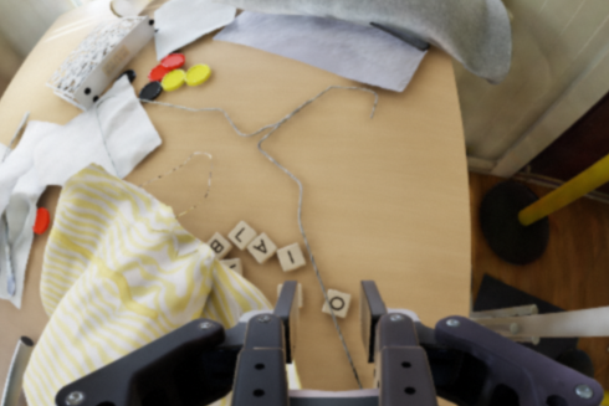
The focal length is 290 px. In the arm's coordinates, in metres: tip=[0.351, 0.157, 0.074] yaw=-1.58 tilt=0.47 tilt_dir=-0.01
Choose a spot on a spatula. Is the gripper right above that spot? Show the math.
Spatula: pixel (21, 345)
Where the gripper would land: (327, 303)
Gap right in the picture ~ -0.336 m
Gap up in the picture ~ -0.082 m
Picture right, in the arm's axes = (cos(yaw), sin(yaw)) = (cos(-1.58), sin(-1.58)) = (-0.009, -1.000)
Picture up, in the arm's axes = (-sin(yaw), cos(yaw)) = (1.000, -0.009)
Move = gap right * picture right + gap up * picture up = -0.336 * (-0.009, -1.000) + (-0.082) * (1.000, -0.009) = (-0.079, 0.337) m
New position = tip + move = (0.351, 0.157) + (-0.079, 0.337) = (0.272, 0.494) m
Distance to move = sqrt((-0.079)**2 + 0.337**2) = 0.346 m
Lined up (within 0.02 m)? 0.346 >= 0.02, so no
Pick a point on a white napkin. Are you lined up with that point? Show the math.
White napkin: pixel (10, 203)
Where the gripper would land: (327, 303)
Gap right in the picture ~ -0.403 m
Gap up in the picture ~ 0.084 m
Picture right, in the arm's axes = (cos(yaw), sin(yaw)) = (cos(-1.58), sin(-1.58)) = (-0.009, -1.000)
Picture up, in the arm's axes = (-sin(yaw), cos(yaw)) = (1.000, -0.009)
Move = gap right * picture right + gap up * picture up = -0.403 * (-0.009, -1.000) + 0.084 * (1.000, -0.009) = (0.088, 0.402) m
New position = tip + move = (0.351, 0.157) + (0.088, 0.402) = (0.439, 0.559) m
Distance to move = sqrt(0.088**2 + 0.402**2) = 0.412 m
Lined up (within 0.02 m)? 0.412 >= 0.02, so no
